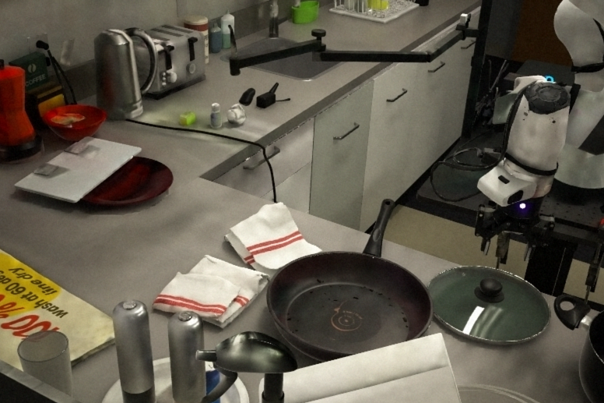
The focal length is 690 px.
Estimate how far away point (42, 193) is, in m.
1.602
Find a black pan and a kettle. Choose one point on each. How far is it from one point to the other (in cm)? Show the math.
Black pan: pixel (377, 300), depth ≈ 138.1 cm
Kettle: pixel (123, 97), depth ≈ 201.6 cm
Offset in the image plane ≈ 87.3 cm
Depth offset = 201.6 - 138.1 = 63.5 cm
Distance = sqrt(offset in the image plane^2 + depth offset^2) = sqrt(87.3^2 + 63.5^2) = 108.0 cm
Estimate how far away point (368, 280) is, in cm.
142.5
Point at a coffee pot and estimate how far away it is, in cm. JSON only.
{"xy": [8, 106], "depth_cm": 171.8}
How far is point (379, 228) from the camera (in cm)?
147.6
